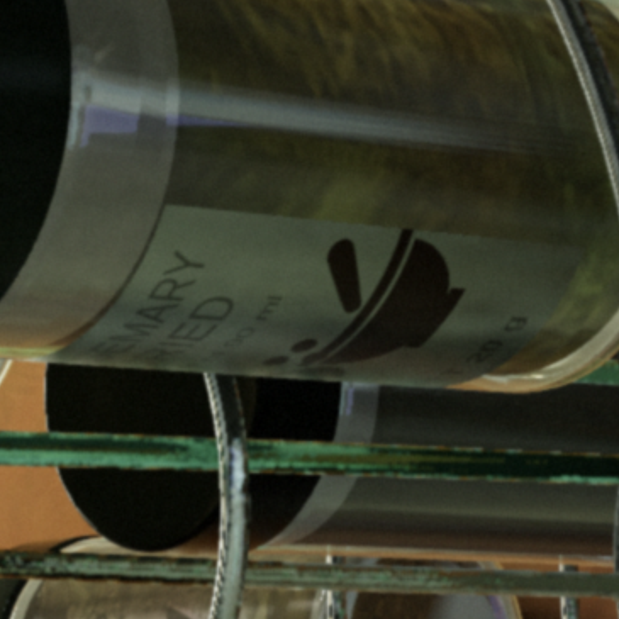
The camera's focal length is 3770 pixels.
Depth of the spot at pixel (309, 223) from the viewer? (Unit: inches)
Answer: Depth: 13.0 inches.
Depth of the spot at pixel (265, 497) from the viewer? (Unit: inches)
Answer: Depth: 18.5 inches.
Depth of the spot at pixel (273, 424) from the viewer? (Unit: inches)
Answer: Depth: 18.3 inches.
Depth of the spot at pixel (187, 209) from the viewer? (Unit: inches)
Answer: Depth: 12.6 inches.
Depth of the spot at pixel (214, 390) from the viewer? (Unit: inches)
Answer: Depth: 14.3 inches.
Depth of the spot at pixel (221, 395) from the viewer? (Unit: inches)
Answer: Depth: 14.3 inches.
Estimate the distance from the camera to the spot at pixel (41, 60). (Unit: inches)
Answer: The camera is 12.1 inches from the spot at pixel (41, 60).
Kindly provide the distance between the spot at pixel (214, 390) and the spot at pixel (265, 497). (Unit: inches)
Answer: That's roughly 4.3 inches.
